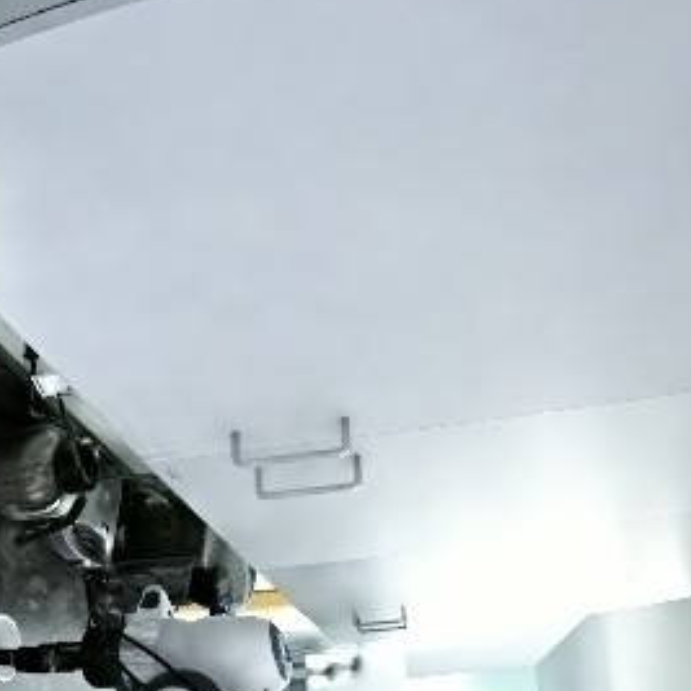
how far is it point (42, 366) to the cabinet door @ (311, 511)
57.8 centimeters
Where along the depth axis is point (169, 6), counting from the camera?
27.8 centimeters
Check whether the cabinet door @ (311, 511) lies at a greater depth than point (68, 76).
yes
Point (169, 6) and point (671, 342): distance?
45.6 centimeters
